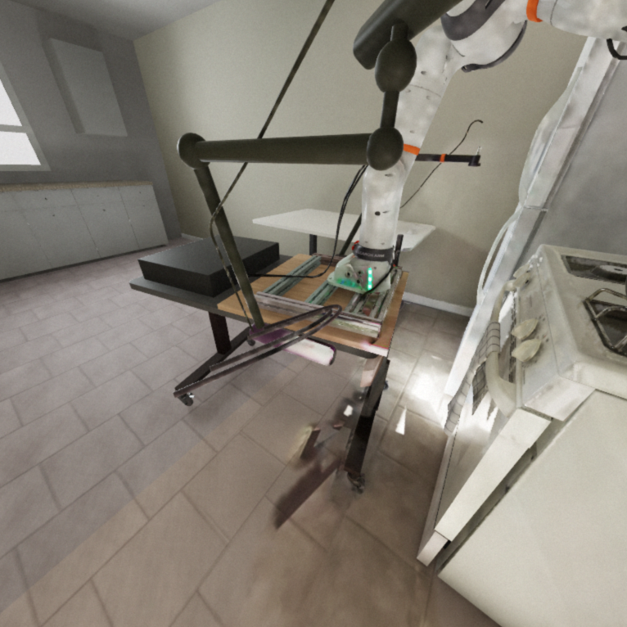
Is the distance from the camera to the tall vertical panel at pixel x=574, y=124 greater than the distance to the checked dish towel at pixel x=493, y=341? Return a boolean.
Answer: true
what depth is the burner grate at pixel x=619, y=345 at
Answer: 0.379 m
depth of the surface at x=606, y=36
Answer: 0.404 m
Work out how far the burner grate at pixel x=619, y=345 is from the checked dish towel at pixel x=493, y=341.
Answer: 0.230 m
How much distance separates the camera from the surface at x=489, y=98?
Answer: 1.597 m
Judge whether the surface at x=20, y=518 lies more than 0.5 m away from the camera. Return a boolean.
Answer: true
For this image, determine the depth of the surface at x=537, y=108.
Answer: 1.503 m
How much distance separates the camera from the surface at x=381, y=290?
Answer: 0.833 m
